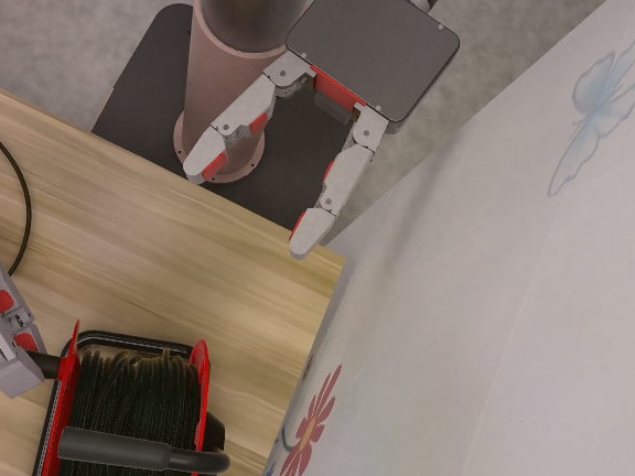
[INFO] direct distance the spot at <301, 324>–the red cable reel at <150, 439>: 35.4 cm
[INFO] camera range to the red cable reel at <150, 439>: 78.2 cm
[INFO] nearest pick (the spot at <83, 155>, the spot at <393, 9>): The spot at <393, 9>
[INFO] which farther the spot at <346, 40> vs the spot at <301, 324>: The spot at <301, 324>
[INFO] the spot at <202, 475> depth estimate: 84.8 cm
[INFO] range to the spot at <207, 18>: 103.4 cm
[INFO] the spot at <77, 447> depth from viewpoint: 69.1 cm
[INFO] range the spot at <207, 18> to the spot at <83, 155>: 25.8 cm
